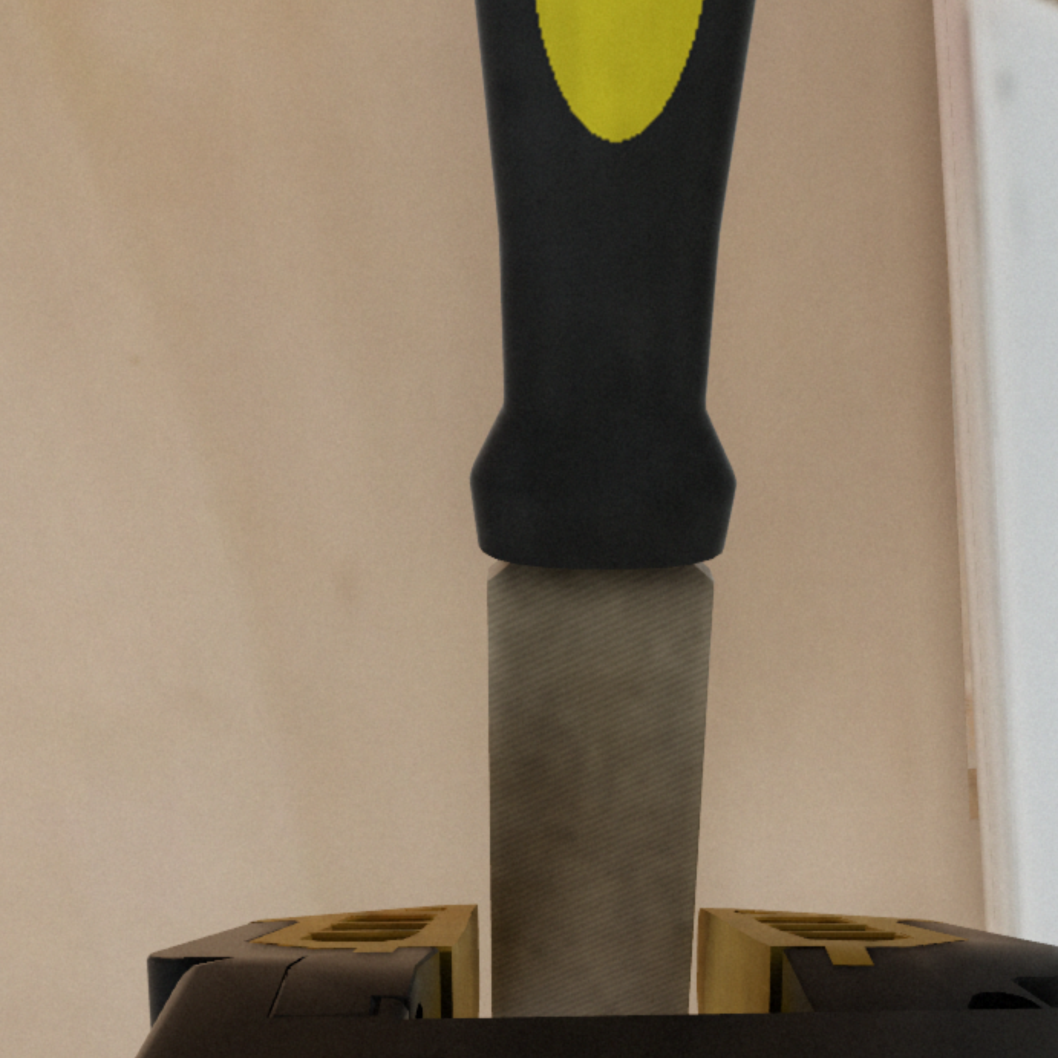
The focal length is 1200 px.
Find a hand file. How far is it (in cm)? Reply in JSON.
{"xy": [630, 519], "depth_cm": 12.7}
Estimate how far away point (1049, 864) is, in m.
0.211
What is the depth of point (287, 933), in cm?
12.3
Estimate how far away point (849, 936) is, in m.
0.123
